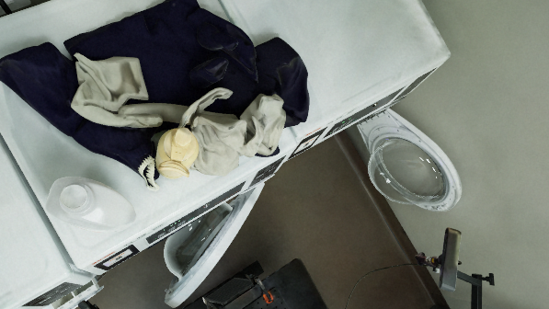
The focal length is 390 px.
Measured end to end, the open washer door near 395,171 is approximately 59 cm.
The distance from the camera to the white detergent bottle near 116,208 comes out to 78 cm.
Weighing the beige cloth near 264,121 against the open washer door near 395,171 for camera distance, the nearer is the beige cloth.
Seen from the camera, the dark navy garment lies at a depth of 103 cm.
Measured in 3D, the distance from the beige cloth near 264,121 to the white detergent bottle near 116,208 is 42 cm.
